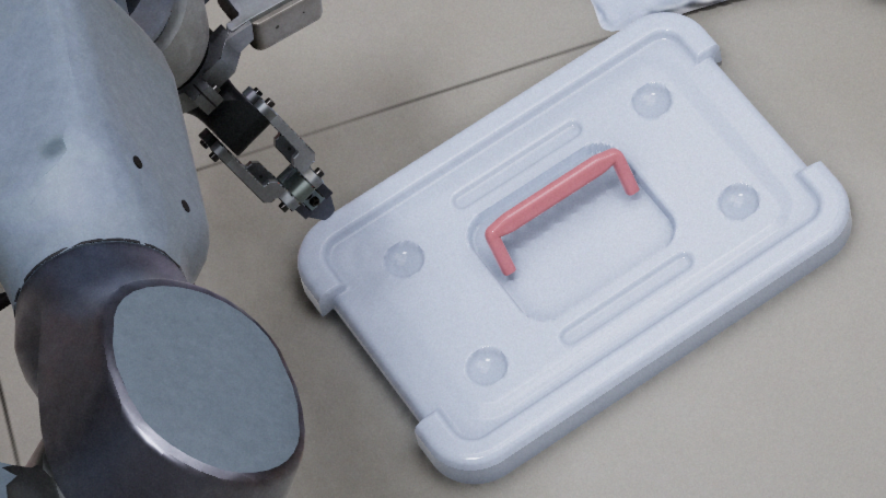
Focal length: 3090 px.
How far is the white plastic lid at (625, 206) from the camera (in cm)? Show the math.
Real span ≈ 26.8 cm
Opposite edges: (380, 369), (762, 116)
Span in pixels = √((762 − 380)² + (369 − 116)²) = 458 px
Distance from the camera = focal length × real span ÷ span in pixels = 3090 × 26.8 ÷ 458 = 180.8 cm
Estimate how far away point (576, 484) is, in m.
1.707
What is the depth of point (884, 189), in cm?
178.1
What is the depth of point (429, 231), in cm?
177.8
